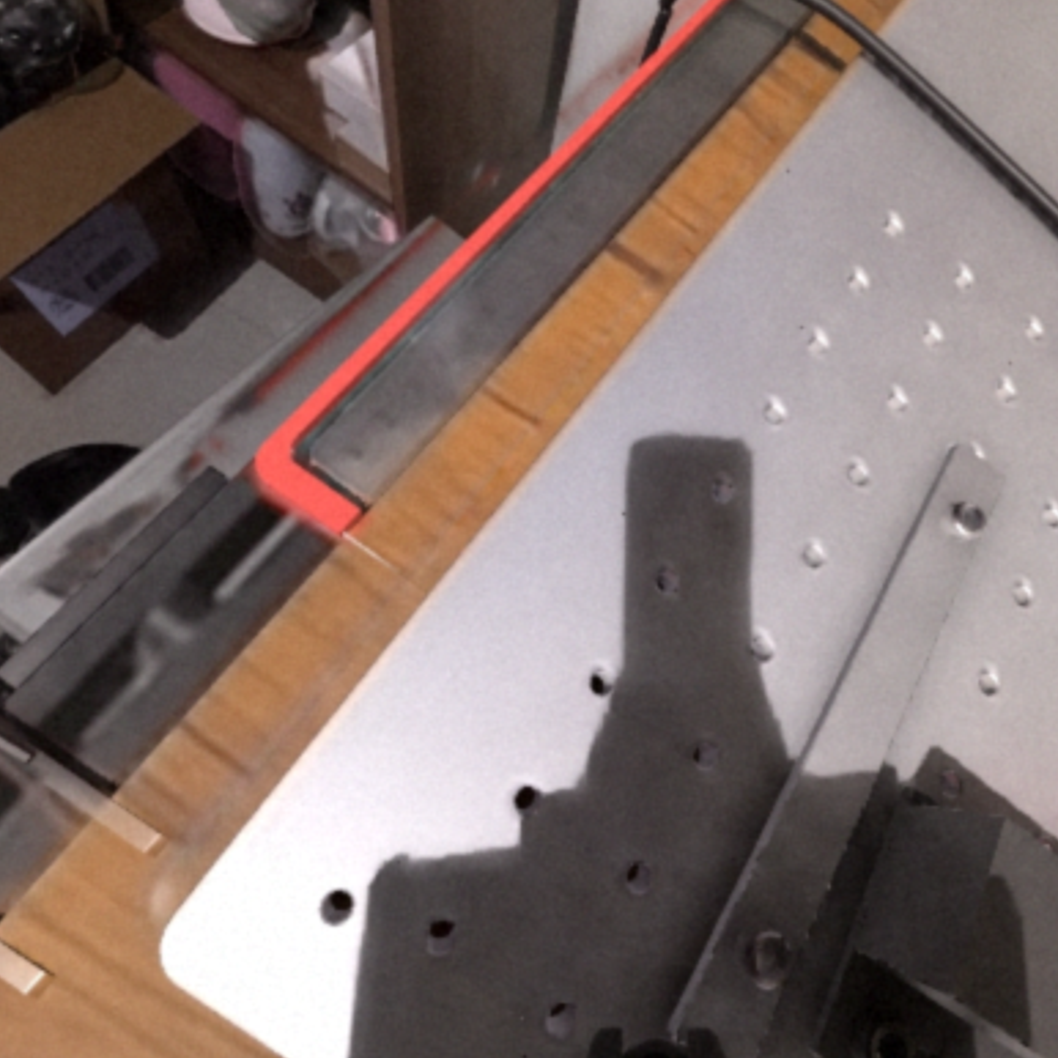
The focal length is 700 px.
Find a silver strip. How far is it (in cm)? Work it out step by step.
Location: (894, 667)
Endpoints: (805, 742), (876, 773)
Apparent size = √((876 - 805)² + (773 - 742)²) = 77 px
True size ≈ 1.6 cm
Depth = focal length · true size / apparent size = 700 · 1.6 / 77 = 14.5 cm
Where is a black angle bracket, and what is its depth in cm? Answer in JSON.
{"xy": [927, 933], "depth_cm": 11.8}
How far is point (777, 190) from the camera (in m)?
0.192
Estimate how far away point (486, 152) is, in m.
0.763
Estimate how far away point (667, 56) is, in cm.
21.0
